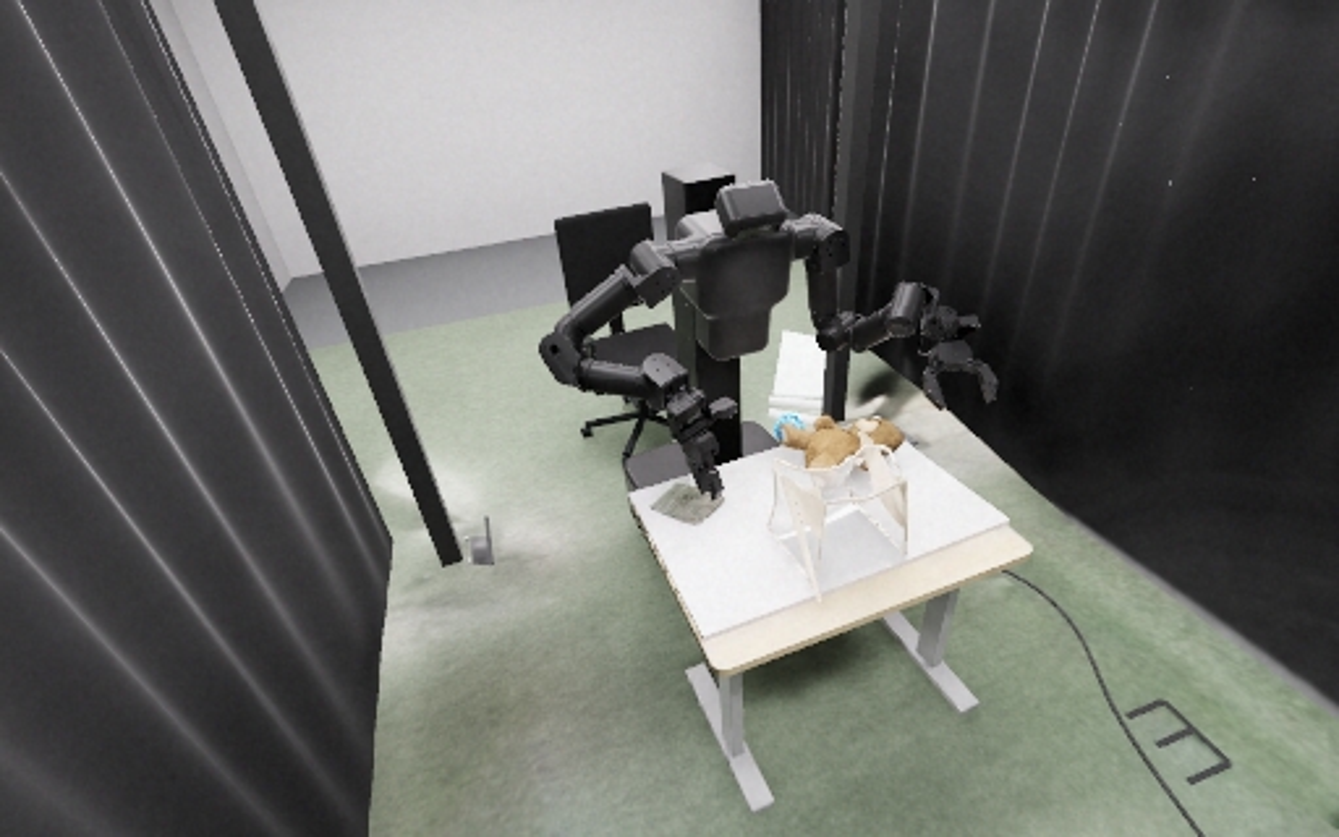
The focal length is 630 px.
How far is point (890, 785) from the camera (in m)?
1.615
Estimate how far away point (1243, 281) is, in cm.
146.6
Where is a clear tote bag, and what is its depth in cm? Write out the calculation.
Position in the image: (822, 503)
Edges: (779, 543), (902, 468)
Size in pixels = sqrt((902 - 779)**2 + (543 - 468)**2) = 144 px
True size ~ 32.6 cm
Depth = focal length * true size / size in pixels = 630 * 32.6 / 144 = 142.6 cm
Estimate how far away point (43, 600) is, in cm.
69.3
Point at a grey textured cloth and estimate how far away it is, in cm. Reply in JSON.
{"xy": [686, 498], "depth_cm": 166.1}
